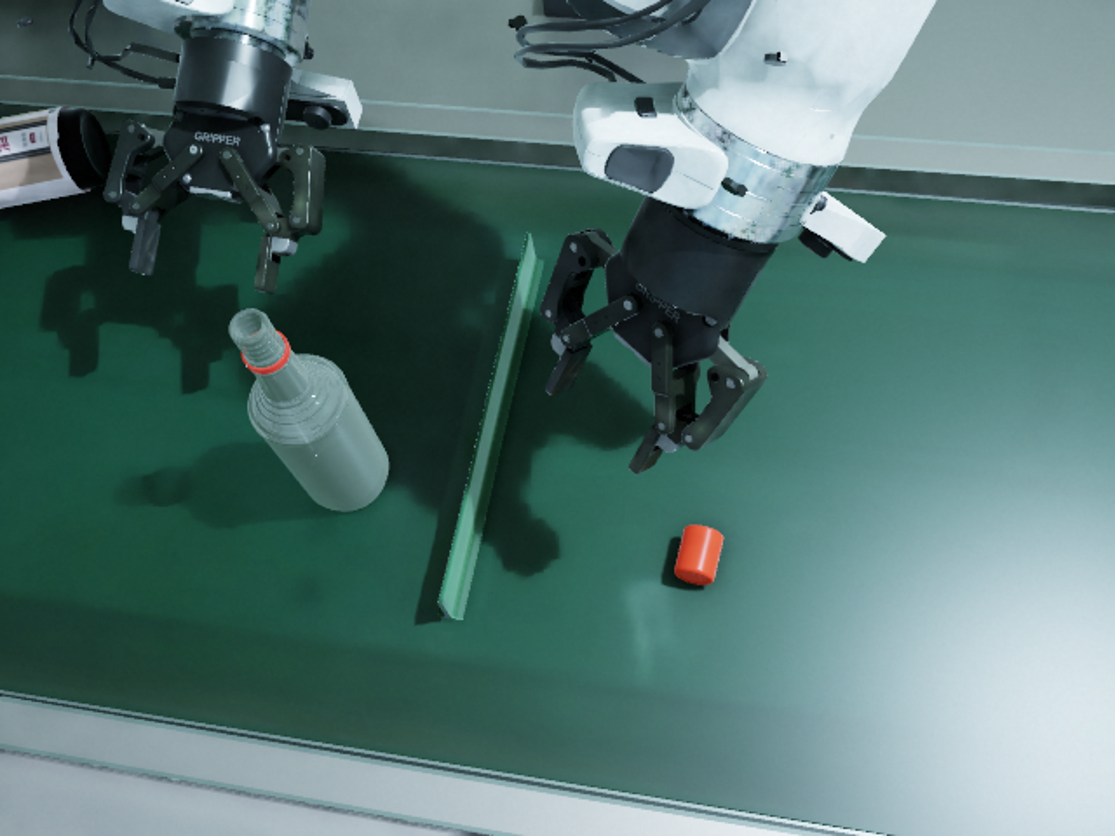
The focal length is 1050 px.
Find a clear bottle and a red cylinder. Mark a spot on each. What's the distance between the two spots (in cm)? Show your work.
Clear bottle: at (316, 443), depth: about 69.6 cm
Red cylinder: at (694, 554), depth: about 74.2 cm
Offset across the image: about 27.0 cm
Depth offset = 74.2 - 69.6 = 4.6 cm
Total distance = sqrt(offset across the image^2 + depth offset^2) = sqrt(27.0^2 + 4.6^2) = 27.4 cm
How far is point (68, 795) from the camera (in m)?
0.720
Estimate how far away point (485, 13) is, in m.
1.017
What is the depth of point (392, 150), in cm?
96.1
